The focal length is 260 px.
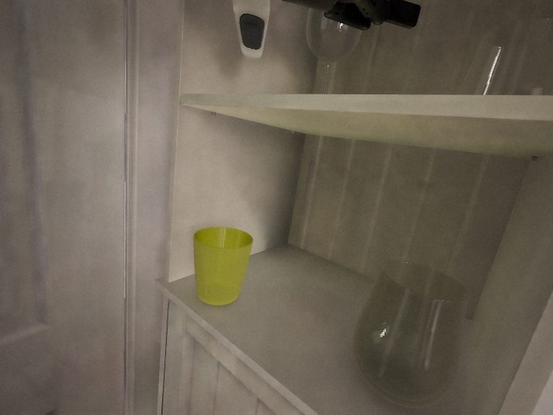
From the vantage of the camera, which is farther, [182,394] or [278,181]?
[278,181]

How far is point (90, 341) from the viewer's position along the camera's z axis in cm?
48.0

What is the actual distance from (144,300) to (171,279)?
0.23 meters

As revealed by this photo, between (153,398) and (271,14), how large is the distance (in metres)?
0.82

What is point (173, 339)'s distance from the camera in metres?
0.38

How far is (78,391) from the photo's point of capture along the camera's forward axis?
1.587 feet

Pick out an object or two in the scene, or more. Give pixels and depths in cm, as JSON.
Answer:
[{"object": "clear glass", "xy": [423, 333], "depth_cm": 20.4}, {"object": "yellow cup", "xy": [219, 246], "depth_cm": 37.6}]

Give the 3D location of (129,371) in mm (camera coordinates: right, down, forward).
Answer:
(-317, 352, 563)

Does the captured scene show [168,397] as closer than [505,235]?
No

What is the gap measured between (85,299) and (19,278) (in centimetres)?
10.2

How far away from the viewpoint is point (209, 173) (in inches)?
14.71

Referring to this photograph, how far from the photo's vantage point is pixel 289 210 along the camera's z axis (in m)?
0.56

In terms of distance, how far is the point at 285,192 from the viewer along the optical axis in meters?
0.53

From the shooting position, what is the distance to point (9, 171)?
0.34 metres

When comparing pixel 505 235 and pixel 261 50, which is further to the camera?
pixel 505 235

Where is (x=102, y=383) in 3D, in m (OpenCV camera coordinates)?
(-0.346, 0.350, 0.521)

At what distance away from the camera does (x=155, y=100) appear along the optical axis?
1.494 ft

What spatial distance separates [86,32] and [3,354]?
0.47 metres
